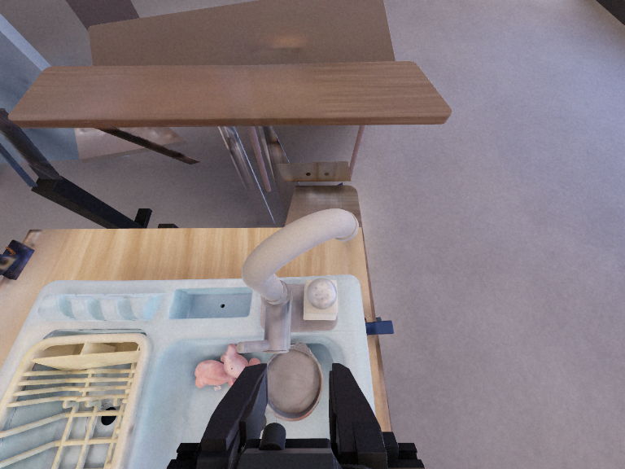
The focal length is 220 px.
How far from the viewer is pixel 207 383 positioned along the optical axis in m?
0.266

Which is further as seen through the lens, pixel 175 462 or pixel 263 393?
pixel 263 393

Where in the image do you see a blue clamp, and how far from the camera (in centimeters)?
[18, 252], 35.8 centimeters

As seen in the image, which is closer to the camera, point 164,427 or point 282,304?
point 282,304

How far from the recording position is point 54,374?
0.251m

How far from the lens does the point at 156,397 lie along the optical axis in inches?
9.12

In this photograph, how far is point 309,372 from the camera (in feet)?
0.787

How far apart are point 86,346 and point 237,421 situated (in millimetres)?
260

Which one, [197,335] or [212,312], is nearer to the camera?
[197,335]

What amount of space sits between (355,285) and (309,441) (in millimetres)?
214

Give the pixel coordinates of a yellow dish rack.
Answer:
(69, 361)

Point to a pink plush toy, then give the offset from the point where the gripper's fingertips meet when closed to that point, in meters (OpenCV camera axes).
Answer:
(207, 372), offset (-0.119, 0.077, 0.134)

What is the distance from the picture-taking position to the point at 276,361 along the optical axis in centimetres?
24.3

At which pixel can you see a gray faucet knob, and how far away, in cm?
(264,344), 19.0 cm

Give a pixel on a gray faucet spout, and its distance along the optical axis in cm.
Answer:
[340,221], 13.1 cm

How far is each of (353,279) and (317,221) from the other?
6.69 inches

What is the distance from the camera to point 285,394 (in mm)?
231

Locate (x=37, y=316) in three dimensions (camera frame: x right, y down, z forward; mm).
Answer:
(-320, 95, 251)

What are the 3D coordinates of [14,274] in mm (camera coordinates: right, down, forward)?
(-475, 64, 345)

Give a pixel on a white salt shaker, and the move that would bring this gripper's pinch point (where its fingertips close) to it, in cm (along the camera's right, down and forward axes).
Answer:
(316,297), offset (1.2, -3.9, 4.7)

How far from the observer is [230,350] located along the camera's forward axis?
0.879 ft

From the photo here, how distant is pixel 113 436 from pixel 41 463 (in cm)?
7.7

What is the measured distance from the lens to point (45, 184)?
73.1cm
